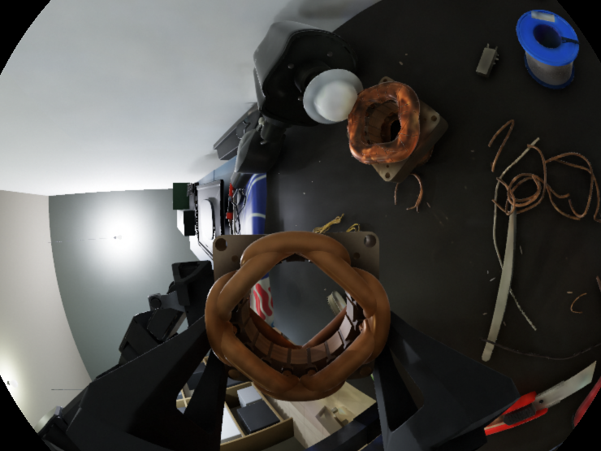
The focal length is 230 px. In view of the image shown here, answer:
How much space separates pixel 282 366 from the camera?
85mm

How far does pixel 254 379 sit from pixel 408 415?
65 mm

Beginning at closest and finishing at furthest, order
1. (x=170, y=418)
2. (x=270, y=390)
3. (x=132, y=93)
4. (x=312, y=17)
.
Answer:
(x=170, y=418), (x=270, y=390), (x=312, y=17), (x=132, y=93)

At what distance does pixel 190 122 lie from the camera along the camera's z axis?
0.663 m

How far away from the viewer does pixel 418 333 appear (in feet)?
0.215

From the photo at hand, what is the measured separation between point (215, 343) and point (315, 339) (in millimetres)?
54

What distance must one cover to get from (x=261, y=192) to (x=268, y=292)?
0.914 ft

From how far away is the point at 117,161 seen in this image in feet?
3.290

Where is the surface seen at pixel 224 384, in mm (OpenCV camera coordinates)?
(-34, 70, 82)

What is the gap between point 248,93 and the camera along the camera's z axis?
511mm

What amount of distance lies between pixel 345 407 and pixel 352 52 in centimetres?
191.1

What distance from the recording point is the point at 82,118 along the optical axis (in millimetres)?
422

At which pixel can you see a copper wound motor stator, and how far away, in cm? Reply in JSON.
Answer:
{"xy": [344, 353], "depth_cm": 7.5}

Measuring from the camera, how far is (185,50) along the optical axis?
300 millimetres

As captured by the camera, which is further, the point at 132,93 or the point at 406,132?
the point at 132,93

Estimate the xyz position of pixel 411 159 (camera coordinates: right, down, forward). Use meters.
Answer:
(0.093, -0.055, 0.175)

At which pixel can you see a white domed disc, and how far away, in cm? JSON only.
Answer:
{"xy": [340, 92], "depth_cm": 17.9}

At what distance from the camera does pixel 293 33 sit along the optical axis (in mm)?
182

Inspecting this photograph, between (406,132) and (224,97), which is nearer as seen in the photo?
(406,132)
